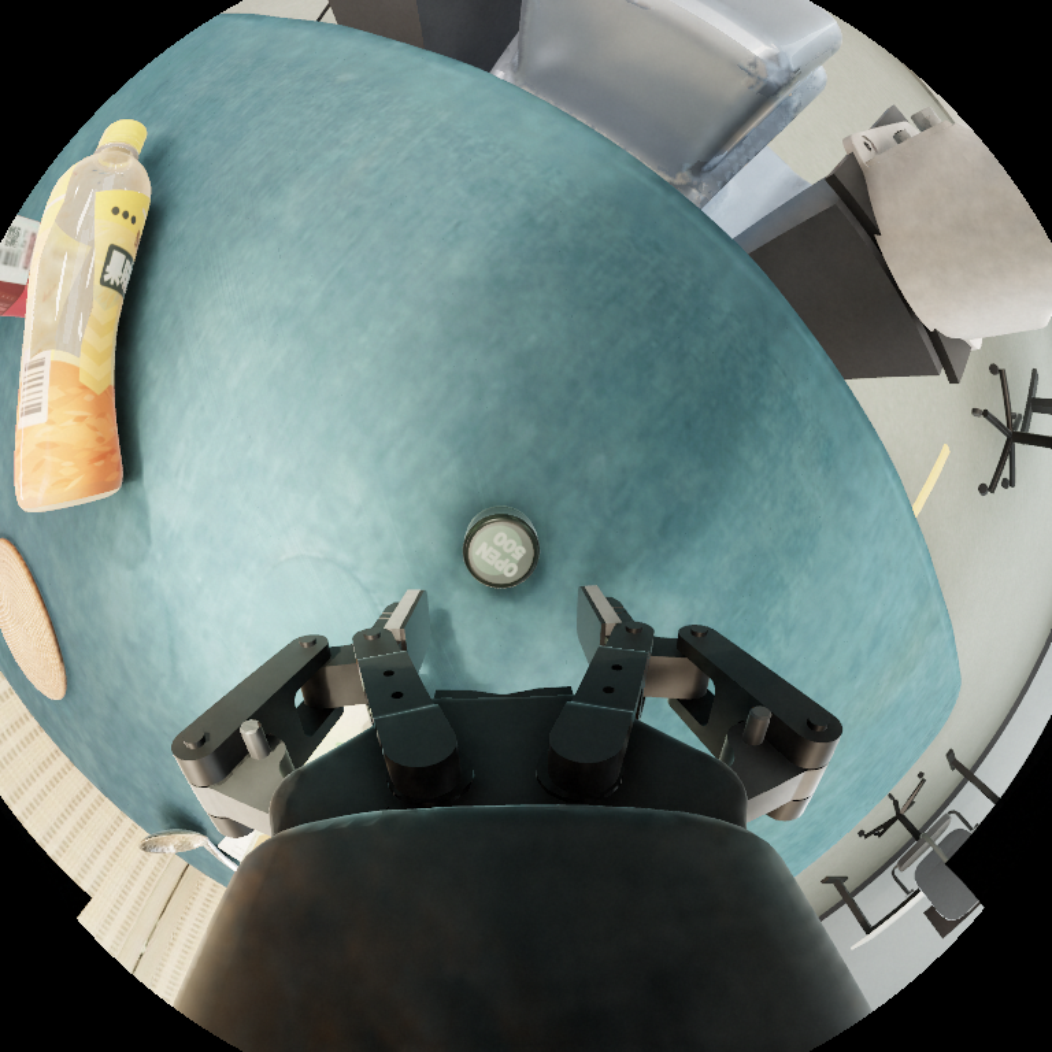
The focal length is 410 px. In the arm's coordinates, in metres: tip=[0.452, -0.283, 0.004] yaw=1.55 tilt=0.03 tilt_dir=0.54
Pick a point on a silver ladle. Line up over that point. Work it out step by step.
Silver ladle: at (197, 838)
Where the gripper would land: (502, 591)
Gap right in the image ≈ -0.298 m
Gap up in the image ≈ -0.259 m
Image right, in the arm's axes = (cos(yaw), sin(yaw)) = (cos(1.55), sin(1.55)) = (0.021, 1.000)
Image up, in the arm's axes = (-sin(yaw), cos(yaw)) = (-1.000, 0.021)
Move = gap right × image right + gap up × image up = -0.298 × (0.021, 1.000) + (-0.259) × (-1.000, 0.021) = (0.253, -0.303) m
Goal = tip + move = (0.452, -0.283) + (0.253, -0.303) = (0.705, -0.586) m
Length of the move = √(0.253² + (-0.303)²) = 0.395 m
Lined up to begin with (within 0.02 m)? 0.395 ≥ 0.02, so no
